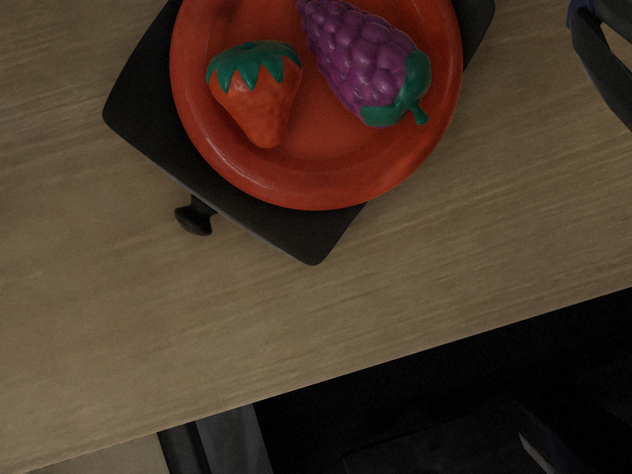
Query: Width of the red strawberry toy at (261, 77) please.
Result: 4.2 cm, roughly.
Query: Depth of the purple grape toy at (388, 86) from the viewer?
Result: Approximately 39.1 cm.
Query: In this picture, how far from the camera is the red strawberry toy at (261, 77)?
Result: Looks like 39.2 cm.
